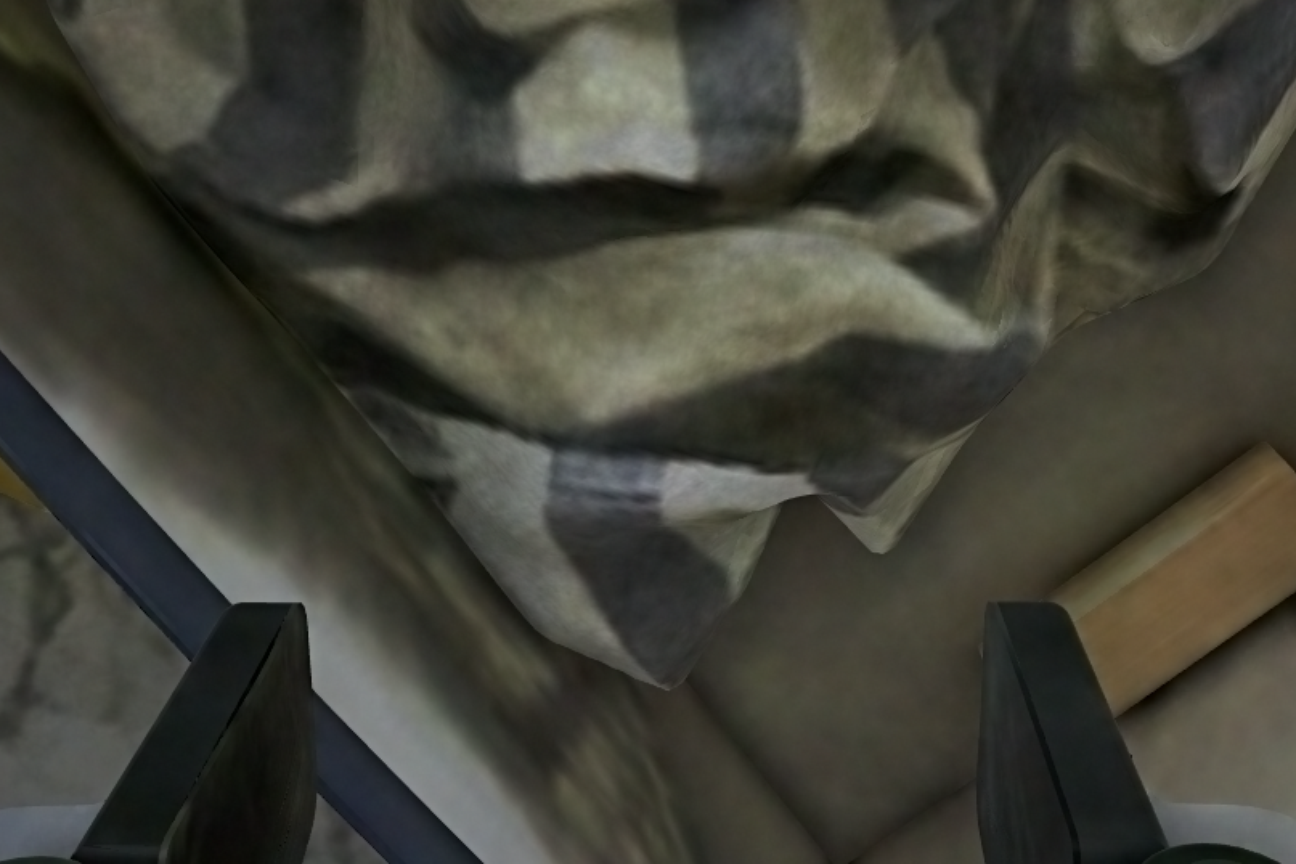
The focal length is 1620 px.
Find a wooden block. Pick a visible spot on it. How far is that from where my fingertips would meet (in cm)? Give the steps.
Where the fingertips would meet: at (649, 678), depth ≈ 14.8 cm
Wooden block: at (1116, 611), depth ≈ 33.3 cm
Forward = object depth - fingertip depth = 33.3 - 14.8 = 18.5 cm
Right of the fingertips ≈ 8.9 cm
Down from the fingertips ≈ 3.5 cm
Total distance = √(forward² + right² + down²) = √(18.5² + 8.9² + 3.5²) = 20.8 cm
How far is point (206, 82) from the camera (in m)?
0.273
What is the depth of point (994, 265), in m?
0.276
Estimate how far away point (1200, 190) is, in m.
0.267
